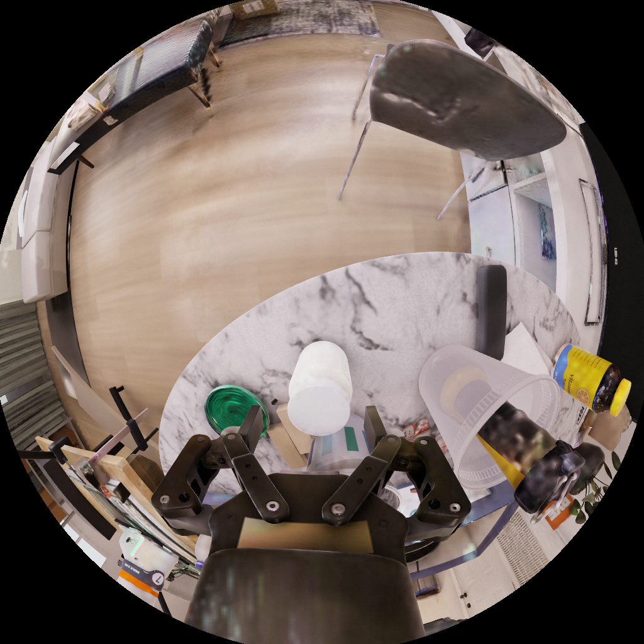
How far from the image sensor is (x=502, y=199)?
21.75 inches

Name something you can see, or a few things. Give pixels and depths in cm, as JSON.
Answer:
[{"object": "yellow container", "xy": [568, 361], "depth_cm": 21.2}, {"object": "grey chair", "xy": [429, 92], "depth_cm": 23.2}]

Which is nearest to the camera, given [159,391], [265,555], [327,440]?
[265,555]

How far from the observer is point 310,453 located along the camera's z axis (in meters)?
0.21

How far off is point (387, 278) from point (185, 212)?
1.12 meters

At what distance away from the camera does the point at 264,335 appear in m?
0.25

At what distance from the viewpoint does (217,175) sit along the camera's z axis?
0.87 meters

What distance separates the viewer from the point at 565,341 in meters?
0.24

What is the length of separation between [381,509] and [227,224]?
1097mm

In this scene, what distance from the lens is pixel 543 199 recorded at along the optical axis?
442 mm

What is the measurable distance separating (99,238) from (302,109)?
147.4cm

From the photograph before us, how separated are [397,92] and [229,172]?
877 millimetres

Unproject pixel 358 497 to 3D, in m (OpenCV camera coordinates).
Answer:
(0.015, 0.071, 0.072)

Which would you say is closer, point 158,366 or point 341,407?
point 341,407

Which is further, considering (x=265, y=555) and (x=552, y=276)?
(x=552, y=276)

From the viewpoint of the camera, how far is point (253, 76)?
71.3 centimetres

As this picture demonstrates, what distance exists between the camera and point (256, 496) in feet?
0.23

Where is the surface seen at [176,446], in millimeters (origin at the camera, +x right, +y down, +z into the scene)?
(-249, 213, 294)
